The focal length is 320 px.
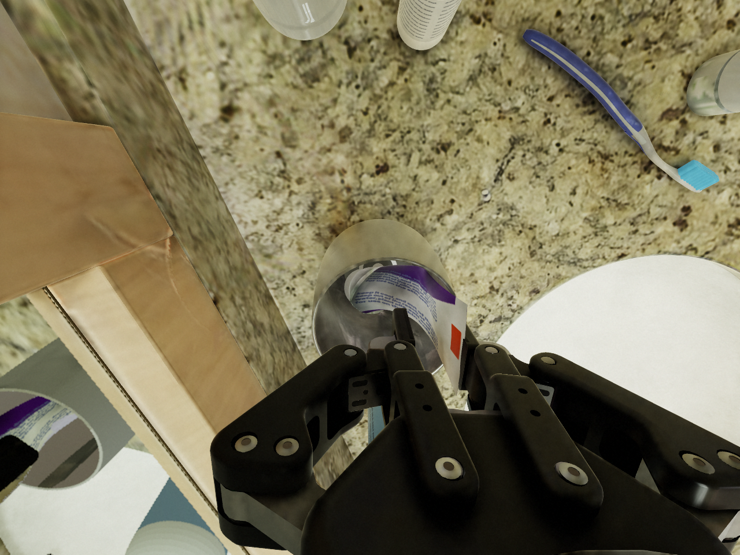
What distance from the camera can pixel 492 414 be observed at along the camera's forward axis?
0.09 m

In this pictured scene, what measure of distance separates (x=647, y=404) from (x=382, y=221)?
162mm

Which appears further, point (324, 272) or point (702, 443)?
point (324, 272)

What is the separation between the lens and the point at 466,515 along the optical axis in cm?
6.4

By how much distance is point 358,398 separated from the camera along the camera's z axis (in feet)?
0.38

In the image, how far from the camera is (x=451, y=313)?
0.14 metres

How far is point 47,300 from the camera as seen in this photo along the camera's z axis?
0.12 meters

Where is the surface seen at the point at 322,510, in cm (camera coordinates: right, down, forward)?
(-0.9, 4.6, 6.4)

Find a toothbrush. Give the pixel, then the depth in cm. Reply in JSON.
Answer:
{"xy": [688, 176], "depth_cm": 24.1}

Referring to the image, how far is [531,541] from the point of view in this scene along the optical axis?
60 millimetres

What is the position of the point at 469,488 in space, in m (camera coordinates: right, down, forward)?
(0.019, 0.041, 0.063)

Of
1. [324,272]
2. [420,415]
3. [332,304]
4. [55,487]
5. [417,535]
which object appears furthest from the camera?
[332,304]

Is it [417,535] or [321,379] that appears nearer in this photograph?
[417,535]

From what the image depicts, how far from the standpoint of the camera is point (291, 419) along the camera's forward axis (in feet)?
0.27

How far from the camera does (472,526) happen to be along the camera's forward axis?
6.2 cm

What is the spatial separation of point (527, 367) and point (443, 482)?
75 mm

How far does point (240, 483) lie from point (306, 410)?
0.075ft

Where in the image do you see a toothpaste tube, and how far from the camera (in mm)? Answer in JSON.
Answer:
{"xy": [378, 288], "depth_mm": 213}

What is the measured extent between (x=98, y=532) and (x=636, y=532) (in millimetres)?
158
